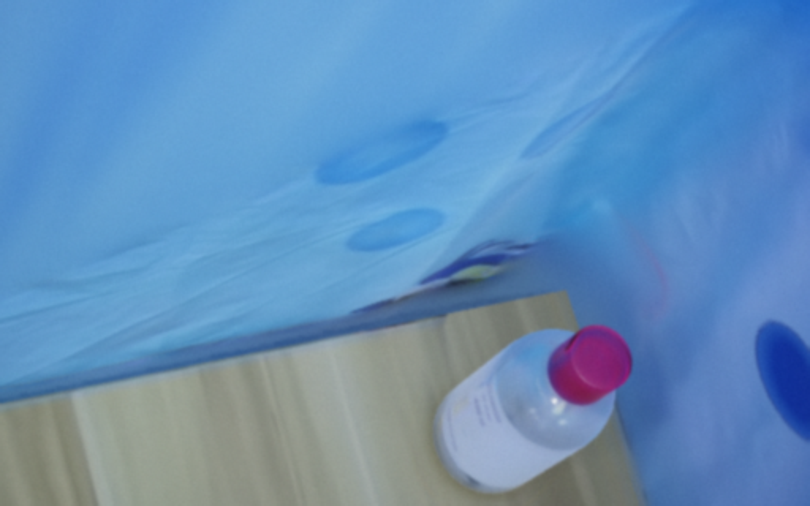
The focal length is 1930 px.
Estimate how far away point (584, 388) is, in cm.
109.7
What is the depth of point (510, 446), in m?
1.158
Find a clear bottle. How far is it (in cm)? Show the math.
Position in the image: (508, 404)
Endpoints: (484, 364), (554, 464)
Apparent size = √((554 − 484)² + (464 − 364)²) = 122 px
Real size ≈ 7.4 cm
Distance = focal length × real size / apparent size = 1930 × 7.4 / 122 = 117.1 cm
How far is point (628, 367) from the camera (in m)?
1.105
